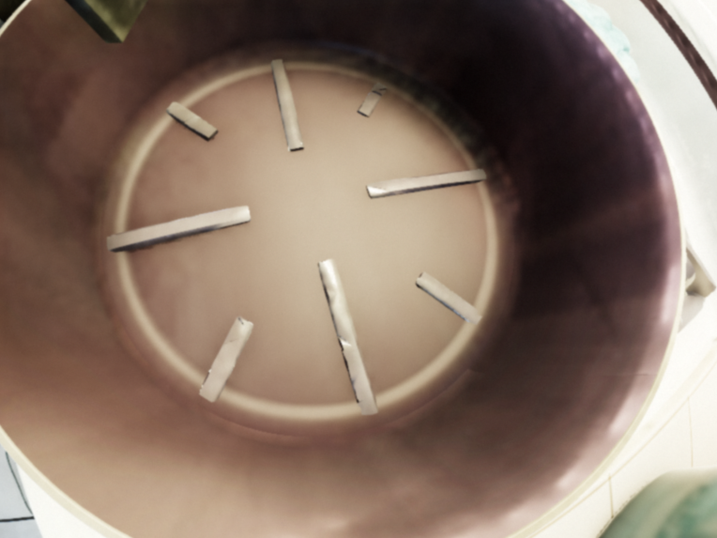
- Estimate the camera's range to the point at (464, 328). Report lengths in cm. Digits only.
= 13.6
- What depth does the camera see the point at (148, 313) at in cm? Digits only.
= 11.2
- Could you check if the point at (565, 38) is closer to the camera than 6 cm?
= Nope.
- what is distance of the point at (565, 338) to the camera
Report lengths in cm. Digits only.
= 9.2
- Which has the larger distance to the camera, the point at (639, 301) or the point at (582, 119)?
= point at (582, 119)
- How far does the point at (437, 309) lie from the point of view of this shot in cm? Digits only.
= 13.6
